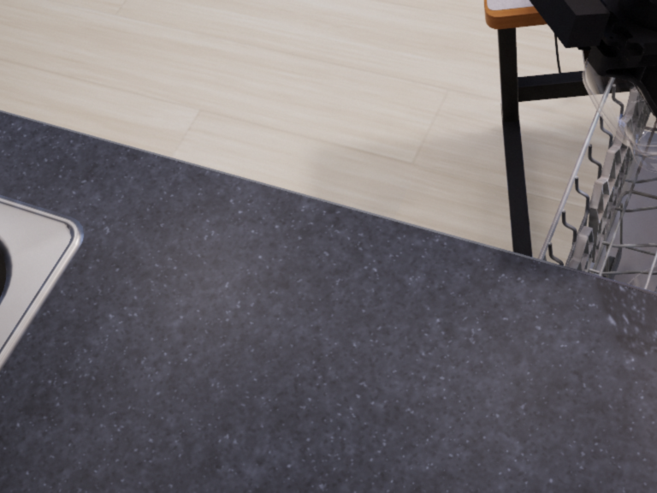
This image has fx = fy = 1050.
Input: Estimate, in the real 3D scene, the distance from the dishwasher rack seen at (610, 192) to the spot at pixel (83, 453).
Output: Straight line: 54.2 centimetres.
Input: how far away is the dishwasher rack seen at (610, 192) from the camera in this shot
Output: That's 99.5 centimetres.
Input: Work out how far the spot at pixel (83, 453) is from the camera's viewpoint.
Output: 74.9 centimetres from the camera.
Input: Quick one: depth of the spot at pixel (73, 454)?
Output: That's 75.0 centimetres.
Input: Please determine how far apart the spot at pixel (73, 454) and the spot at pixel (245, 442) are.
Output: My estimate is 12.7 centimetres.
Input: dist the spot at pixel (591, 320) to the spot at pixel (328, 312)?
Output: Straight line: 18.9 centimetres.
